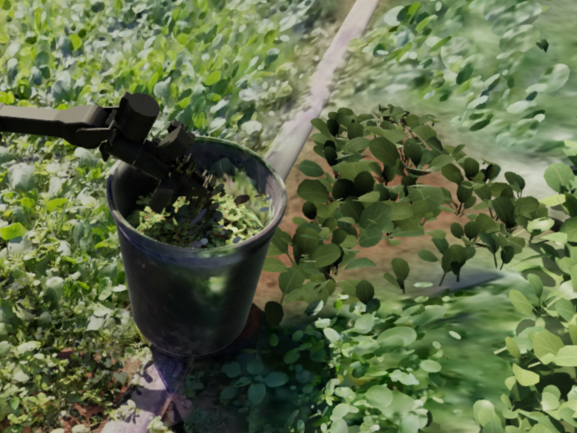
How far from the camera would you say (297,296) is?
1.323m

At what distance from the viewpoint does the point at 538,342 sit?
1.262 m

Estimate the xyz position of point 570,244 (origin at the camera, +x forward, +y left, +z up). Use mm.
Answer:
(1542, -698, -79)

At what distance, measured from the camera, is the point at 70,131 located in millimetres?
985

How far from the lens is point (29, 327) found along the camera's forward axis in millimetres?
1155

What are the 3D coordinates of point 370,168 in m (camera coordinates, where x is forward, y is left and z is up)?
(1.660, -0.220, 0.129)

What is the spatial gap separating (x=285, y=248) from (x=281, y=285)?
121 mm

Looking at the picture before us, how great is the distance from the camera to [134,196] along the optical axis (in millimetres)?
1180

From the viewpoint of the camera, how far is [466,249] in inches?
58.77

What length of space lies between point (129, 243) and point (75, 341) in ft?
1.204

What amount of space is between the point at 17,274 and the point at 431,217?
1068 millimetres

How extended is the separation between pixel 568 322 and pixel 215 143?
87.0 centimetres

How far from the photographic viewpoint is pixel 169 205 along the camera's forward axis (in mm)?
1093

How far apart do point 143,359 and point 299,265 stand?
0.451 m

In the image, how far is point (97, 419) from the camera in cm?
110.5

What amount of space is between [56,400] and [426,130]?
1.333 m

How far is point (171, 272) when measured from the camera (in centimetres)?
101.1

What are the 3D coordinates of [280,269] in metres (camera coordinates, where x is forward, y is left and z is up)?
(1.367, 0.022, -0.129)
